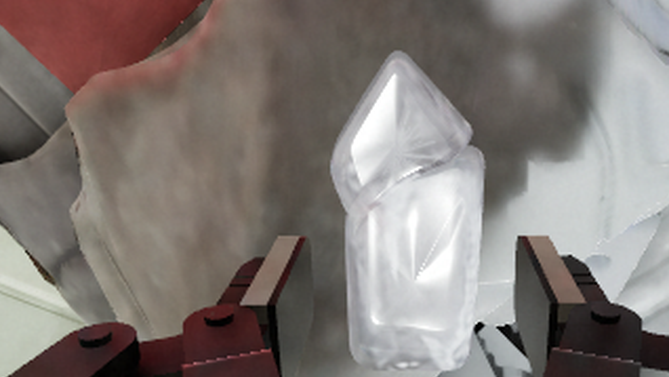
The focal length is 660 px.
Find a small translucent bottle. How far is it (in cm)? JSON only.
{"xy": [407, 316], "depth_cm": 17.6}
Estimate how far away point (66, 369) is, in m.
0.098
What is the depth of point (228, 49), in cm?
17.4
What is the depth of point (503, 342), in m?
0.264
